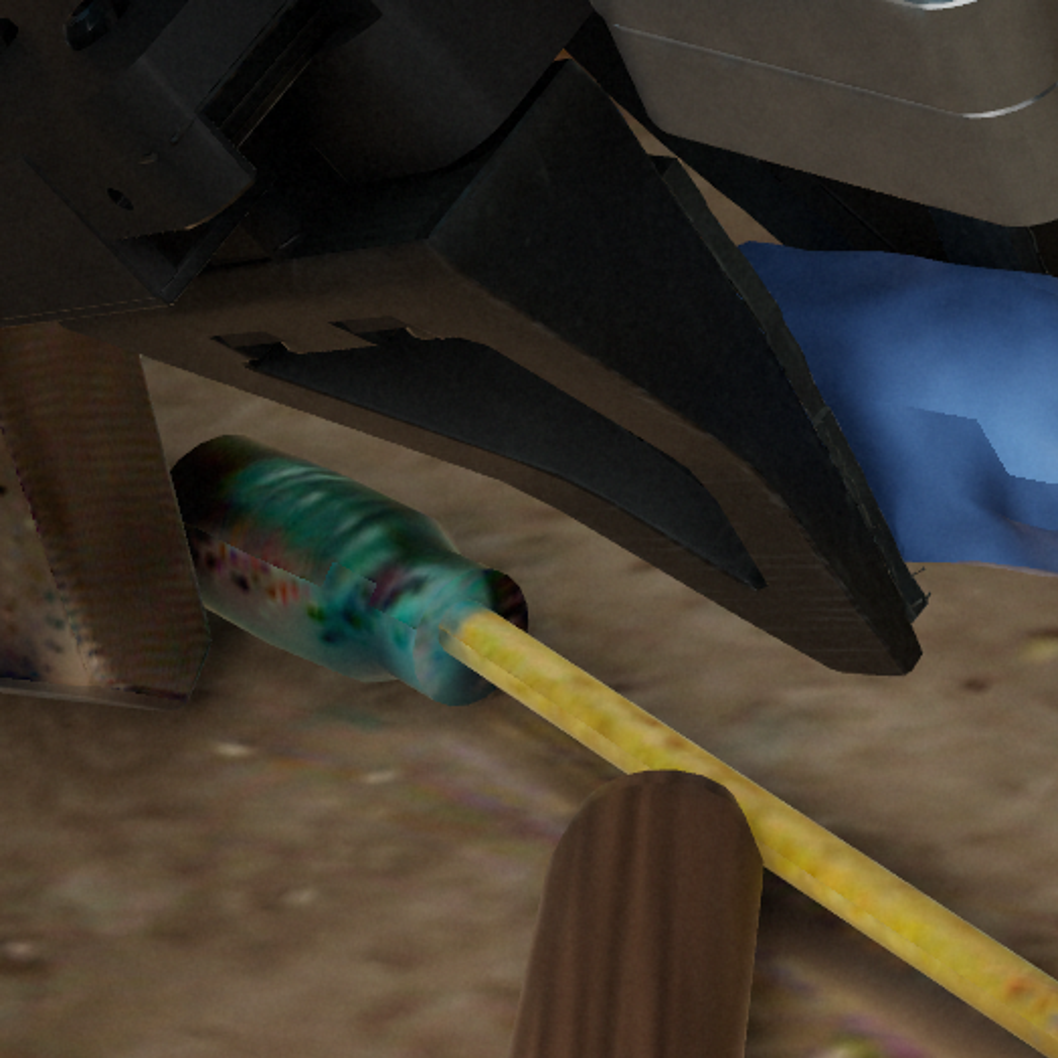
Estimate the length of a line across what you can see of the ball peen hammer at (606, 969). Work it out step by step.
True size ~ 3.8 cm
Edges: (528, 961), (750, 985)
Apparent size = sqrt((750 - 528)**2 + (985 - 961)**2) = 223 px
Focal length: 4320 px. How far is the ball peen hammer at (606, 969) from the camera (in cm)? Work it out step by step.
Depth = focal length * true size / apparent size = 4320 * 3.8 / 223 = 73.6 cm
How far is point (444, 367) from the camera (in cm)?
39.3
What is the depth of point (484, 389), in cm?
39.4
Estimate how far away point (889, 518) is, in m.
0.391
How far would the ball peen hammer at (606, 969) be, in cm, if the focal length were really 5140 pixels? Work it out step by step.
Depth = focal length * true size / apparent size = 5140 * 3.8 / 223 = 87.6 cm
